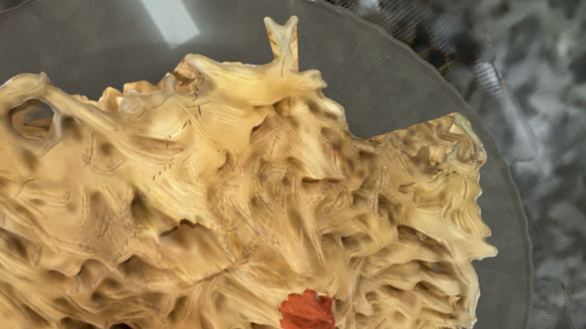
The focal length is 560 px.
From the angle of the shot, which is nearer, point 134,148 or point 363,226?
point 134,148

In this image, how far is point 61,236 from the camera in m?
0.156

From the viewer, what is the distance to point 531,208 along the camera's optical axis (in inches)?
8.14

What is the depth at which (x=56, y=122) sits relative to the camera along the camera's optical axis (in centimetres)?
15.7

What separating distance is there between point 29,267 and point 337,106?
0.338 ft

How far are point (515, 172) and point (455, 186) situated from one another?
4.5cm

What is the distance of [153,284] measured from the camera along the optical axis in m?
0.162

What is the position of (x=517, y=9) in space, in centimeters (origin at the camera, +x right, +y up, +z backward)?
(7.3, 5.0, -18.3)

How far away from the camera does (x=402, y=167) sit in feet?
0.555

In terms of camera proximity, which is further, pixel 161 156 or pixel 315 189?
pixel 315 189

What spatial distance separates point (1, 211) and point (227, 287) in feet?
0.239

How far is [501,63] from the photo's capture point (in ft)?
0.618

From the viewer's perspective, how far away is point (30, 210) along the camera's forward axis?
155mm

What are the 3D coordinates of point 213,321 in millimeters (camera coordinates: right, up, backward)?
(-25, -50, -178)

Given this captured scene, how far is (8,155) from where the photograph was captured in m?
0.153

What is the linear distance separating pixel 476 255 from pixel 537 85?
0.205ft

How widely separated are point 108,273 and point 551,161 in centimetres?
15.4

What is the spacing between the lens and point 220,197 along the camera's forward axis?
0.162 metres

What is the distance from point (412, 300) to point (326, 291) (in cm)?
3.9

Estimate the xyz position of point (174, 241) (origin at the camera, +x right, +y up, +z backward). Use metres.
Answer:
(-0.035, -0.023, -0.164)

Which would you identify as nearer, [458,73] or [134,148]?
[134,148]
